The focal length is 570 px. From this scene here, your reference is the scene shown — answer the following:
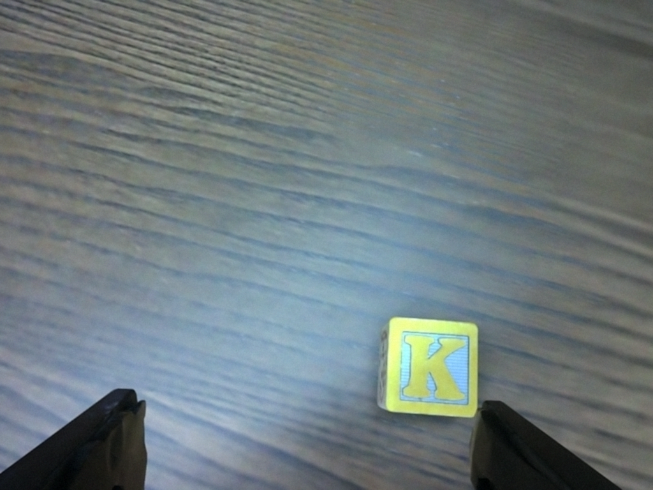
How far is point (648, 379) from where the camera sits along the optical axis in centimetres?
21.3

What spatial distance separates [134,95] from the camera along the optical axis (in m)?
0.24

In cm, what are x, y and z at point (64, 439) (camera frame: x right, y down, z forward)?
(-3.4, 2.6, 7.4)

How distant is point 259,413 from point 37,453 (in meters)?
0.14

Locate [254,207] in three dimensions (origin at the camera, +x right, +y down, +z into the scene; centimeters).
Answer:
(-2.9, -1.5, 22.8)

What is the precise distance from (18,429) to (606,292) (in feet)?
0.75

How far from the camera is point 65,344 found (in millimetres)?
215

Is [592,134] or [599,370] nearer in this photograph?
[599,370]

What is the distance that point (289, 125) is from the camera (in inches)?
9.32

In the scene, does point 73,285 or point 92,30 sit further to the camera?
point 92,30

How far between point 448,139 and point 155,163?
0.12 m

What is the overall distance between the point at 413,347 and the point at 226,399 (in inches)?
2.92

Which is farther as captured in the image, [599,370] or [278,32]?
[278,32]

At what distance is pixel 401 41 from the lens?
0.809 ft

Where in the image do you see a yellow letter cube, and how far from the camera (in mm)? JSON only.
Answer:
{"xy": [414, 376], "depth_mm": 183}

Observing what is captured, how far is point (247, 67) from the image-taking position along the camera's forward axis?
0.24 meters

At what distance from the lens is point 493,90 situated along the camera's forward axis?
24.1 cm

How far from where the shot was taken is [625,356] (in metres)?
0.21
